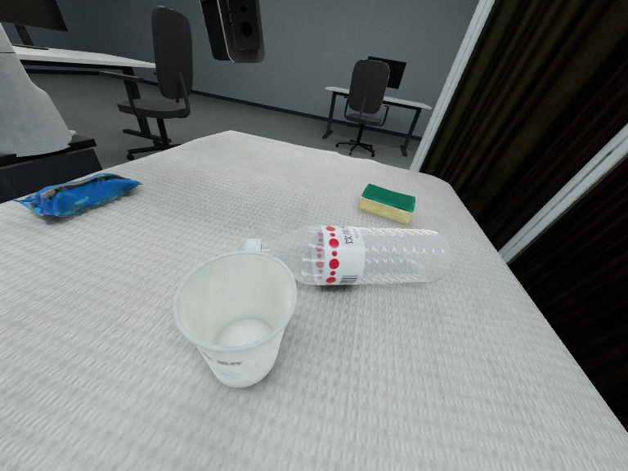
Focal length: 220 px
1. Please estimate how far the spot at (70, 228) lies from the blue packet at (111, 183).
about 8.2 centimetres
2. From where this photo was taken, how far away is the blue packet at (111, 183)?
about 31.3 centimetres
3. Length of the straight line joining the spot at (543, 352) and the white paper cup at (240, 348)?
about 30.0 centimetres
